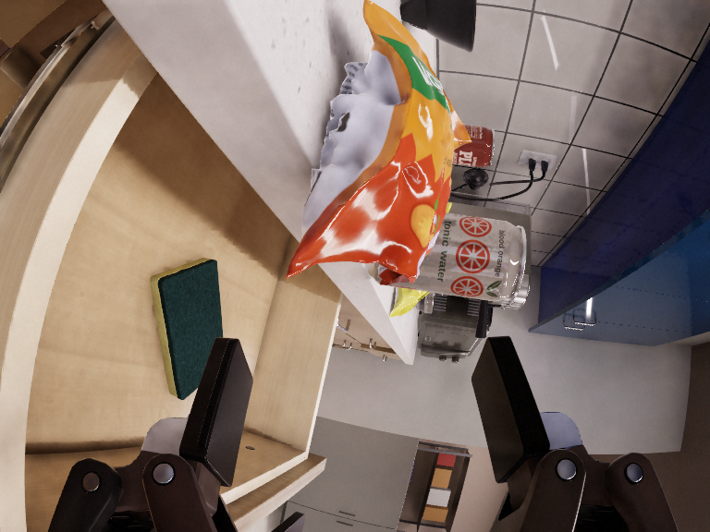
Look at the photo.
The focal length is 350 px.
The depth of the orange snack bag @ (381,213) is 4.4in.
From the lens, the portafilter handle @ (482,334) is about 34.2in away.
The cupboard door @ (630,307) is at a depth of 36.0in.
